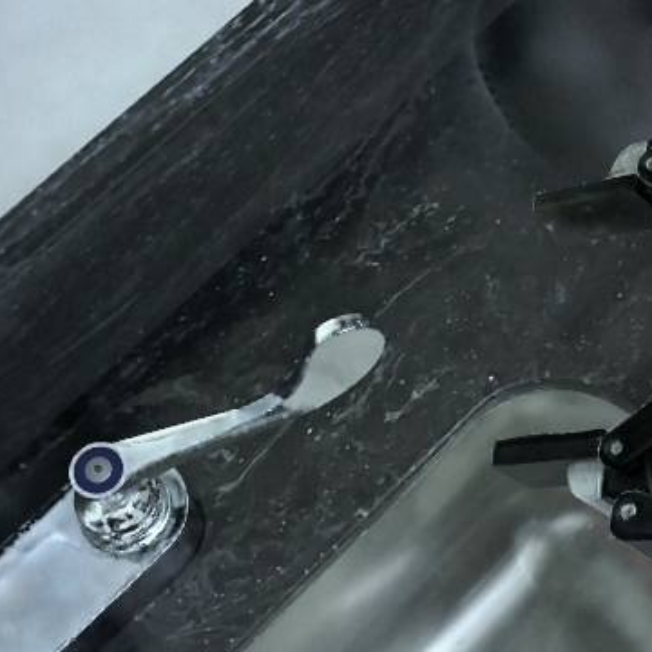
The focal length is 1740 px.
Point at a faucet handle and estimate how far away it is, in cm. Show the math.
Position in the image: (325, 370)
Edges: (76, 491), (383, 332)
Apparent size = √((383 - 76)² + (491 - 332)²) = 346 px
True size ≈ 11.7 cm
Distance from the camera = focal length × true size / apparent size = 1740 × 11.7 / 346 = 58.8 cm
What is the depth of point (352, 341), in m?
0.551
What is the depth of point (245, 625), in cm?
62.2
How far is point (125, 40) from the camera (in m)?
0.561
